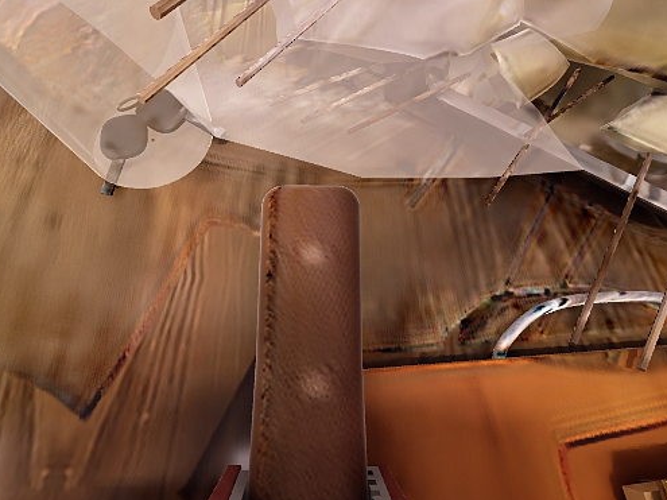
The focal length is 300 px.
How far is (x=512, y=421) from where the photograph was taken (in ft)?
0.376

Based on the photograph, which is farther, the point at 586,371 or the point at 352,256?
the point at 586,371

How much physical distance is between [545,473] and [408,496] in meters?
0.050

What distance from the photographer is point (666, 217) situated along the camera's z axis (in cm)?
18.5

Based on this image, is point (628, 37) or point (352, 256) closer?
point (352, 256)

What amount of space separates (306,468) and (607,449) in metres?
0.116

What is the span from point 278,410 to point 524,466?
3.81 inches

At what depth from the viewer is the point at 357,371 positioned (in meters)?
0.081

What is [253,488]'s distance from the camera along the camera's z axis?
66mm

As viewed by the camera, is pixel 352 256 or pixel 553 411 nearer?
pixel 352 256

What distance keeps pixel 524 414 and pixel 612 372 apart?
0.041 metres

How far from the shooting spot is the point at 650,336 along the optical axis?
0.129 m

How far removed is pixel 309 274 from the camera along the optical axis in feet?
0.291

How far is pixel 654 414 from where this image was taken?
0.121 m

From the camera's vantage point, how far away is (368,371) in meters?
0.118

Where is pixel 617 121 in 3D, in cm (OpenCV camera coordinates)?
(14.3, -6.3, 18.1)

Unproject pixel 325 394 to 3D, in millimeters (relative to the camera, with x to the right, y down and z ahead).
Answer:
(-3, 39, 75)
